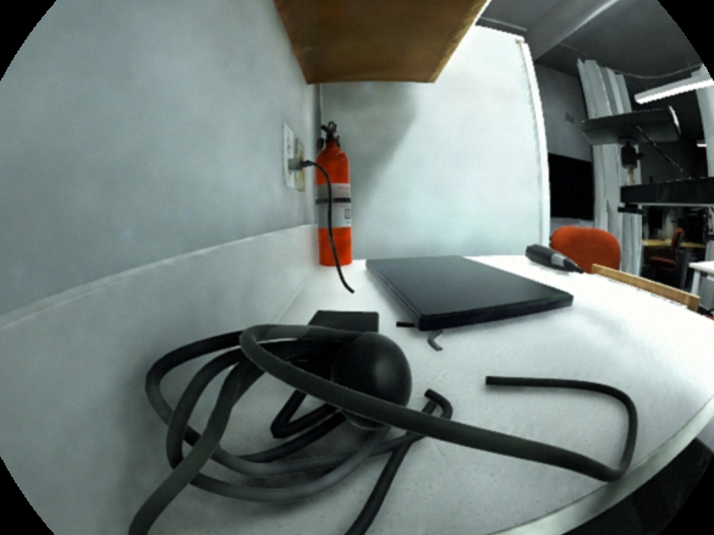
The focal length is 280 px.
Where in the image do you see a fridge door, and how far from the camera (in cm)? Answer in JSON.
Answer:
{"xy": [543, 174], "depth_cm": 75.6}

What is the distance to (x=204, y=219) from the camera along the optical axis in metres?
0.196

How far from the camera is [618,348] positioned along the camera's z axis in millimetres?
176

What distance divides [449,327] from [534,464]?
7.06 inches

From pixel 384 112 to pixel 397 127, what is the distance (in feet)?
0.195

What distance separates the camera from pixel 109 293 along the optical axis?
3.21 inches

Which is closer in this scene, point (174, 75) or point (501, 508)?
point (501, 508)

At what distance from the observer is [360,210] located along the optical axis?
77.7 cm

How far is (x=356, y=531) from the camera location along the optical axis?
0.238 feet

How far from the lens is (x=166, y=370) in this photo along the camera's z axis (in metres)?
0.088

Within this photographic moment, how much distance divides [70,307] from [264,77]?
0.374 m

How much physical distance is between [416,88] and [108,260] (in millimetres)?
863

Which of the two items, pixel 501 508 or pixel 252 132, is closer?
pixel 501 508

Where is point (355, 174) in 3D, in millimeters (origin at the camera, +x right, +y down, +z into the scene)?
(-5, -265, 756)

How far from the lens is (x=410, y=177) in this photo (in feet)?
2.488

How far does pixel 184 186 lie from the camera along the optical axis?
16.4cm

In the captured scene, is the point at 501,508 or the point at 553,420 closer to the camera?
the point at 501,508

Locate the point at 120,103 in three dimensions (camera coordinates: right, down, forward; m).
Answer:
(-0.123, -0.086, 0.088)
